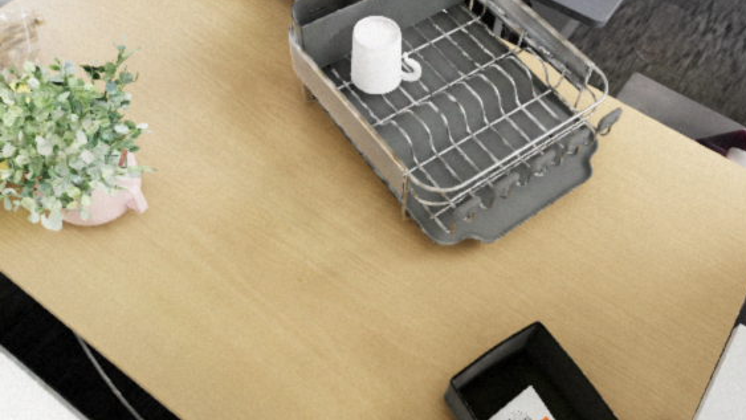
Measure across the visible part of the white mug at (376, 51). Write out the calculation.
Real size ≈ 10.5 cm
Opposite edges: (363, 18), (392, 90)
Size in pixels = √((392 − 363)² + (90 − 18)²) = 78 px
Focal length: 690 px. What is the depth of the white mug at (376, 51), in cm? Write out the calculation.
Distance = focal length × real size ÷ size in pixels = 690 × 10.5 ÷ 78 = 92.9 cm
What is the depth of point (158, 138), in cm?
96.4
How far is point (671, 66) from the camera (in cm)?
218.1
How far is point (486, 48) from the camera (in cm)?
105.7
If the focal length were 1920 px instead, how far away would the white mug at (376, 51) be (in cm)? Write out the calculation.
Distance = focal length × real size ÷ size in pixels = 1920 × 10.5 ÷ 78 = 258.5 cm
